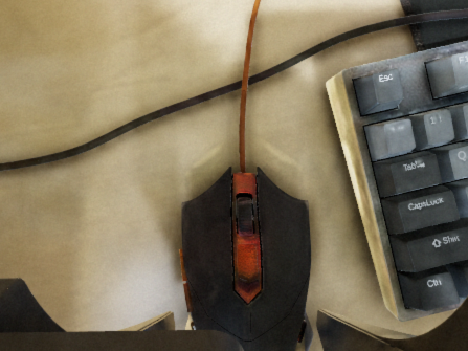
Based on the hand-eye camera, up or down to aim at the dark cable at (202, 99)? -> Up.
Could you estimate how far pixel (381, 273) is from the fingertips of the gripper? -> 76 mm.
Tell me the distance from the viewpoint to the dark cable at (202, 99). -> 165 mm.
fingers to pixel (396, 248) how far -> 84 mm.
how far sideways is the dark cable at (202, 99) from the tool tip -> Left 25 mm.
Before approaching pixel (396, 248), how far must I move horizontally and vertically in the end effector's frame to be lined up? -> Right 75 mm, then up 37 mm.
